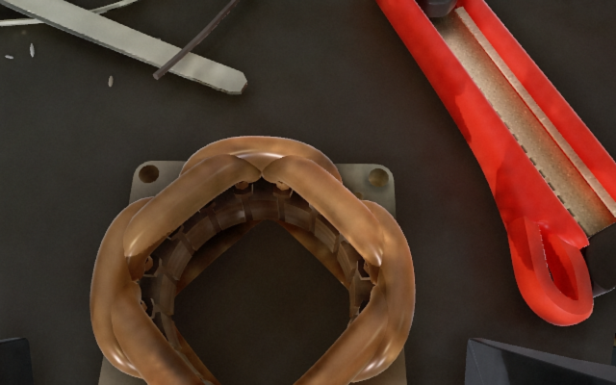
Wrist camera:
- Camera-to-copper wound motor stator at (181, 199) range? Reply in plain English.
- Somewhere near 10.6 centimeters.
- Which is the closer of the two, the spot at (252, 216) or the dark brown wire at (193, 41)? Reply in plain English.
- The spot at (252, 216) is closer.
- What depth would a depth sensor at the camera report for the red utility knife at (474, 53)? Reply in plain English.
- About 16.4 centimeters from the camera.
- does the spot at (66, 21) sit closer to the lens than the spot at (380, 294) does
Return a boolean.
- False
